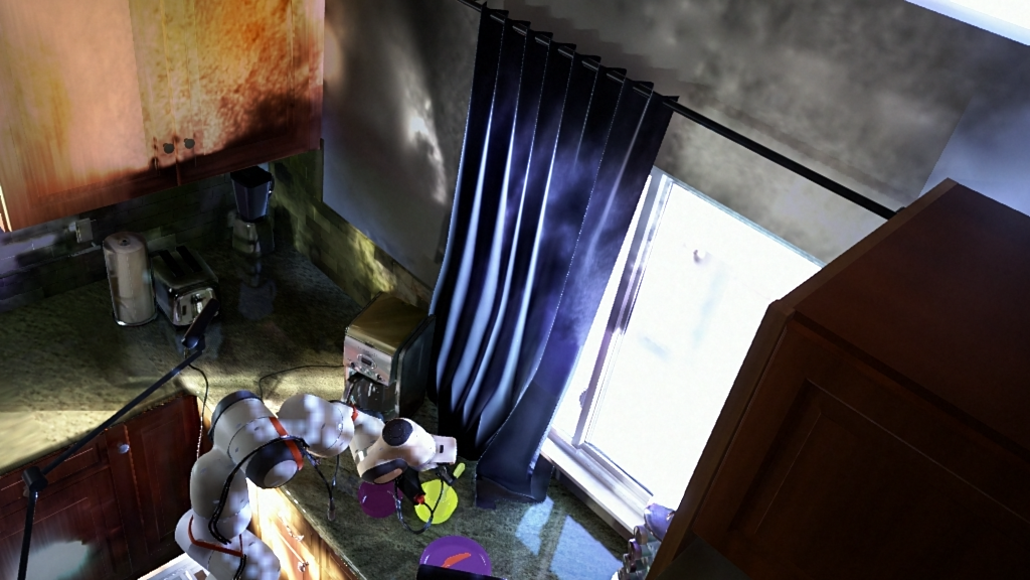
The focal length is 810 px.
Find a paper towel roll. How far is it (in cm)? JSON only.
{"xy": [128, 292], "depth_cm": 251.6}
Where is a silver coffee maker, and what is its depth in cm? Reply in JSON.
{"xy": [371, 347], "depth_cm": 221.0}
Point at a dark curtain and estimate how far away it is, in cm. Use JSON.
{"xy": [573, 164], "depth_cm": 184.6}
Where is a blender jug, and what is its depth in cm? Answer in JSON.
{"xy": [251, 210], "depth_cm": 286.7}
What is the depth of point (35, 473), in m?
1.82
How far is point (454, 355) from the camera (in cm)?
241.4
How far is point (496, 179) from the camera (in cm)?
205.8
